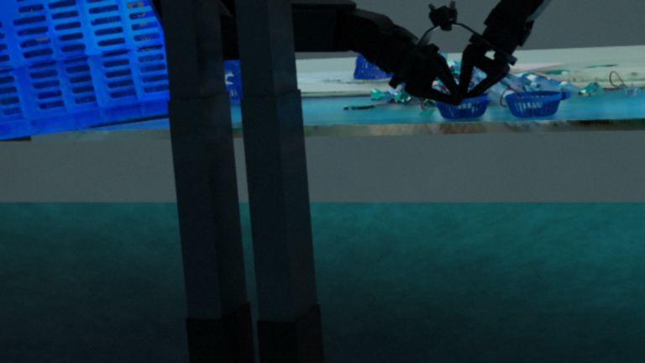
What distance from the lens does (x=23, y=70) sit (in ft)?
7.426

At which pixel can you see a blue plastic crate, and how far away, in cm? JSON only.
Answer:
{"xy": [70, 114], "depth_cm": 229.4}

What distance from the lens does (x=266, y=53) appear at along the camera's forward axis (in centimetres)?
151.3

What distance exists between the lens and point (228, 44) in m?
1.980

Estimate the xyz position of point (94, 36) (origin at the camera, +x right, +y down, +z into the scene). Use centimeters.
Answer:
(-38.9, -24.7, 227.4)

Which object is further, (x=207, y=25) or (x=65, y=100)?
(x=65, y=100)

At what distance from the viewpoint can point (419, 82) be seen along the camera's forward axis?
2.067 m

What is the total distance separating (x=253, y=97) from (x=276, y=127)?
4.4cm

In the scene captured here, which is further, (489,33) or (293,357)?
(489,33)

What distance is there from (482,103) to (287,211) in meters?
0.628

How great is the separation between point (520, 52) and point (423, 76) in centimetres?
85.5

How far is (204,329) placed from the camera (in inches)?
63.17

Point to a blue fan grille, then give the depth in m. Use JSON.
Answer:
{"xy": [458, 115], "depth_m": 2.075}

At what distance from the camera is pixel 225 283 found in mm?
1606

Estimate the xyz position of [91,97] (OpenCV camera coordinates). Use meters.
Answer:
(-0.402, -0.147, 2.315)

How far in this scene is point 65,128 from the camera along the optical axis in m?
2.297

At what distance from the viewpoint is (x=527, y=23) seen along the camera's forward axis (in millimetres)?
2095

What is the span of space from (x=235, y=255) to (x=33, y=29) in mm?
1064

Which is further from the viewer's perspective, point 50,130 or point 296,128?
point 50,130
